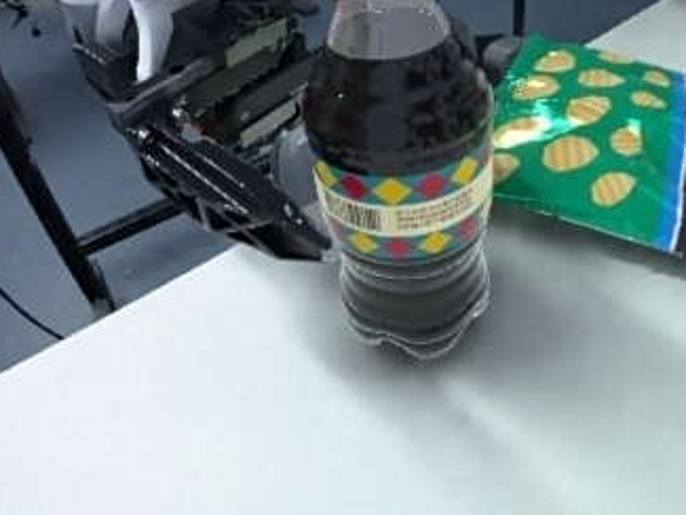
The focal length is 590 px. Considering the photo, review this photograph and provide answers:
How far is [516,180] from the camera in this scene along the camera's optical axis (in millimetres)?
252

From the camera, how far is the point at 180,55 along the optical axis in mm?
198

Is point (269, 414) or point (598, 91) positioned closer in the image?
point (269, 414)

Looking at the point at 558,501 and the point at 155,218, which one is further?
the point at 155,218

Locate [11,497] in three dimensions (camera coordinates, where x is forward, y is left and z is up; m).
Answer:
(0.198, 0.127, -0.100)

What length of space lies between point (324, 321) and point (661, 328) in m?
0.138

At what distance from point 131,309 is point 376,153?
16.3cm

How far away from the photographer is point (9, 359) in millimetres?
1245

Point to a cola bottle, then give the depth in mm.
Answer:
(372, 157), 152 mm

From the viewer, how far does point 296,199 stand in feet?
1.714

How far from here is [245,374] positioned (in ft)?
0.758

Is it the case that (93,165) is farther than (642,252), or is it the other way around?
(93,165)

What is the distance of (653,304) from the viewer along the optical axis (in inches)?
8.74

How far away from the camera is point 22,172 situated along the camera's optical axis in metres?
0.941

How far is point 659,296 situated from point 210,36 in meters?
0.203

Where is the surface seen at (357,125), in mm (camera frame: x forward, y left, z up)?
(150, -4, 34)

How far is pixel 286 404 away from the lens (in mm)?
219
